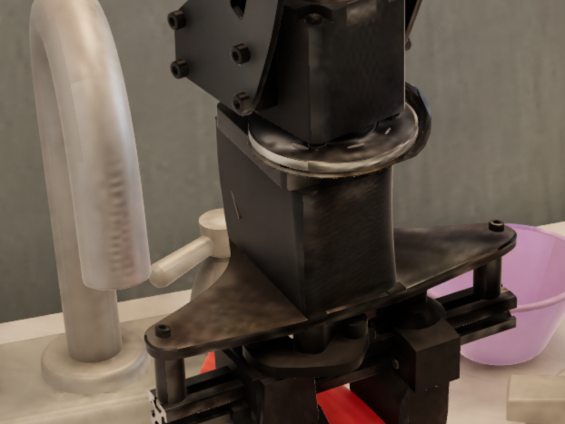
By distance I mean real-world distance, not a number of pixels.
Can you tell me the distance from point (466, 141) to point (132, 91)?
0.148 m

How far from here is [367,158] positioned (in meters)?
0.402

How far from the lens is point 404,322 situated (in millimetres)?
450

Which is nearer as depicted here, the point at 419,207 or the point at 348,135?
the point at 348,135

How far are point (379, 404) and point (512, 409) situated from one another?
0.115 m

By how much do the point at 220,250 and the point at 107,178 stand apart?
119 millimetres

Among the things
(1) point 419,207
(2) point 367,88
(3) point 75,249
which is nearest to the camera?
(2) point 367,88

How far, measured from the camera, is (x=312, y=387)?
17.11 inches

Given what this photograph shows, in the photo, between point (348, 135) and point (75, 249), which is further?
point (75, 249)

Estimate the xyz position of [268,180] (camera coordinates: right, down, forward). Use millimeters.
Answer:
(-3, -8, 422)

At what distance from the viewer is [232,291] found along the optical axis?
43.8 cm

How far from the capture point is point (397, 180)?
2.489ft

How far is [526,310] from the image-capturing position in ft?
1.966

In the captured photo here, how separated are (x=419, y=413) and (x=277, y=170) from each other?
87 millimetres

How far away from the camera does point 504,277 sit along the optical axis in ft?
2.142

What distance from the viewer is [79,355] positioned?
0.606 m

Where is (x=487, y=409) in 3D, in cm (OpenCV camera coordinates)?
(6.9, 6.6, 60.4)
